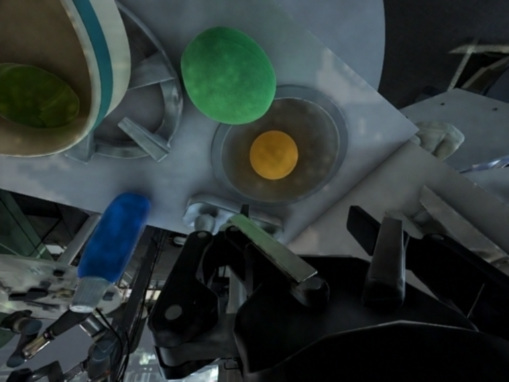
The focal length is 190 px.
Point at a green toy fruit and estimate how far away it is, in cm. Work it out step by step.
Position in the image: (238, 76)
Opposite edges: (197, 107), (259, 45)
Size in the image = √((259 − 197)² + (107 − 45)²) = 88 px
Physical size ≈ 5.9 cm
Distance from the camera = focal length × physical size ÷ size in the image = 190 × 5.9 ÷ 88 = 12.7 cm
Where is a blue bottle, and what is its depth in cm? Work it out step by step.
Position in the image: (105, 244)
Opposite edges: (95, 275), (138, 194)
Size in the image = √((138 − 95)² + (275 − 194)²) = 92 px
Physical size ≈ 9.7 cm
Distance from the camera = focal length × physical size ÷ size in the image = 190 × 9.7 ÷ 92 = 20.0 cm
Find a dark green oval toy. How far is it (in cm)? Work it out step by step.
Position in the image: (37, 91)
Opposite edges: (39, 68), (39, 128)
Size in the image = 128 − 68 = 60 px
Physical size ≈ 3.9 cm
Distance from the camera = focal length × physical size ÷ size in the image = 190 × 3.9 ÷ 60 = 12.3 cm
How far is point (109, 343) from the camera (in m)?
1.03
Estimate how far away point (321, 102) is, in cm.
19.4
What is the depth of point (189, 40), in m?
0.15
